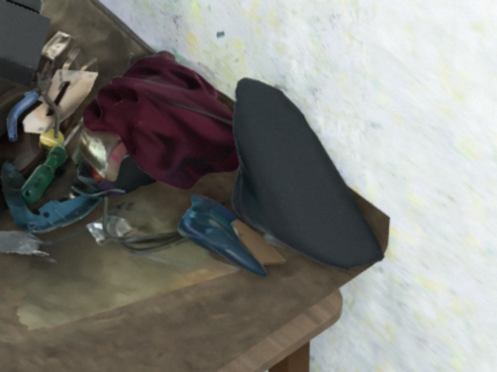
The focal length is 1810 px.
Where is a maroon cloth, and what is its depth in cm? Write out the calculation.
Pixel: (189, 134)
Opposite edges: (112, 78), (234, 170)
Size in the image = sqrt((234 - 112)^2 + (170 - 78)^2) = 153 px
True size ≈ 20.7 cm
Distance = focal length * true size / size in the image = 1810 * 20.7 / 153 = 244.9 cm
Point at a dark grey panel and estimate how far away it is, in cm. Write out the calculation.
Pixel: (272, 135)
Opposite edges: (234, 105), (331, 265)
Size in the image = sqrt((331 - 234)^2 + (265 - 105)^2) = 187 px
True size ≈ 24.8 cm
Distance = focal length * true size / size in the image = 1810 * 24.8 / 187 = 240.0 cm
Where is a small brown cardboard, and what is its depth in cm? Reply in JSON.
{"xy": [252, 242], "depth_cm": 239.8}
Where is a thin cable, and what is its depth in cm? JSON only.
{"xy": [159, 234], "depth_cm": 242.0}
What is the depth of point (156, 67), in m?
2.525
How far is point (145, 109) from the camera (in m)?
2.434
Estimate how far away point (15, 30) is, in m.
2.133
